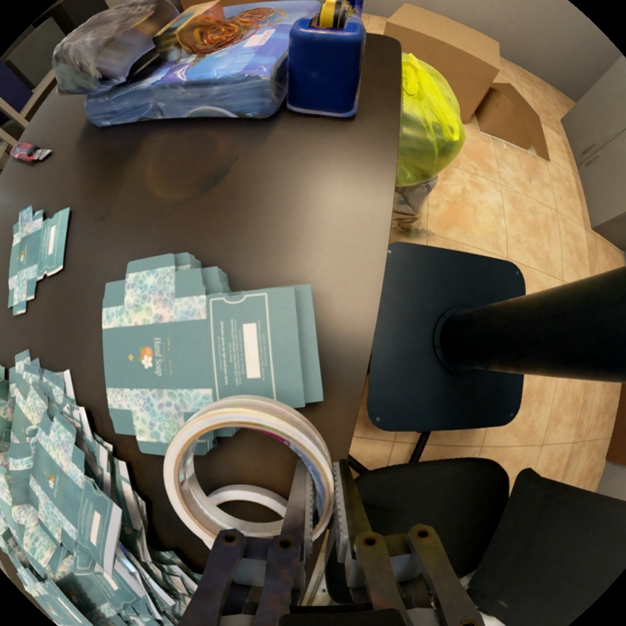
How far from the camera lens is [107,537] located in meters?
0.129

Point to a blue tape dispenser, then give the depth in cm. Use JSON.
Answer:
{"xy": [312, 47], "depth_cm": 16.2}

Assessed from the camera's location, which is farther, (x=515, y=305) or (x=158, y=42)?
(x=515, y=305)

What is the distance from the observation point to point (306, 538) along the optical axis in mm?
83

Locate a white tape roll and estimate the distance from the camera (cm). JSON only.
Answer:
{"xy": [200, 525], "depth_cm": 11.5}

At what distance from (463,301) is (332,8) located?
758 millimetres

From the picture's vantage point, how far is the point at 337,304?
0.213m

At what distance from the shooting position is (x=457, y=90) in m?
0.928

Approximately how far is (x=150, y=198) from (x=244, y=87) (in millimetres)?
139

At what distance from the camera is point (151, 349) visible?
179 millimetres

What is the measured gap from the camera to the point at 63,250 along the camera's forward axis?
0.716ft

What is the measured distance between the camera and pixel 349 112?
224 millimetres

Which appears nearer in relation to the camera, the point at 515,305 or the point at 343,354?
the point at 343,354

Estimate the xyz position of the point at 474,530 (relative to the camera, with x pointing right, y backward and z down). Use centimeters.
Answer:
(41.8, -47.8, 56.6)

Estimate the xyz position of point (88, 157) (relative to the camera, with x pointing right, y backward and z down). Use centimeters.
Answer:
(-29.0, -23.7, -20.2)

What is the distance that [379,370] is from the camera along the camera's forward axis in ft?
2.315

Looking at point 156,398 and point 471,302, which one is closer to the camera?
point 156,398

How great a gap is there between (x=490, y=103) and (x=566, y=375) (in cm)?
174.9

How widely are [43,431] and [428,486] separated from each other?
27.11 inches
